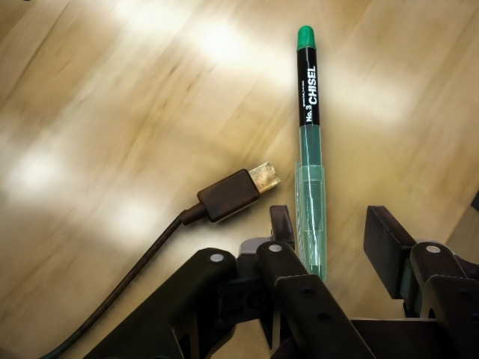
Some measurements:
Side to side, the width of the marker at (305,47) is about 1.0 cm.
